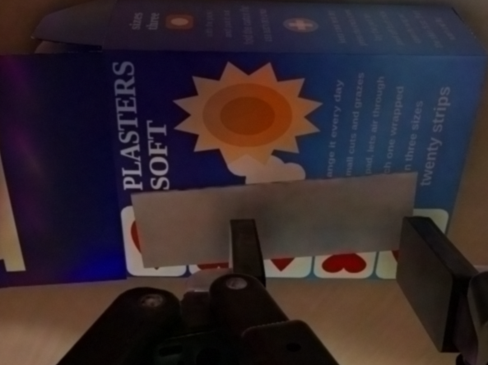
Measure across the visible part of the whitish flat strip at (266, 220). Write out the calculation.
Real span ≈ 8.4 cm
Edges: (137, 231), (413, 209)
Span in pixels = sqrt((413 - 137)^2 + (231 - 209)^2) = 277 px
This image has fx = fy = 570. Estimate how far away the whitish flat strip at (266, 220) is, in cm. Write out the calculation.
Depth = focal length * real span / span in pixels = 570 * 8.4 / 277 = 17.3 cm
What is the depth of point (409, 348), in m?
0.252
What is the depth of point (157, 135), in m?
0.162
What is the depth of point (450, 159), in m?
0.166
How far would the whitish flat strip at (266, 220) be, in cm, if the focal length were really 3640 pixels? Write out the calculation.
Depth = focal length * real span / span in pixels = 3640 * 8.4 / 277 = 110.4 cm
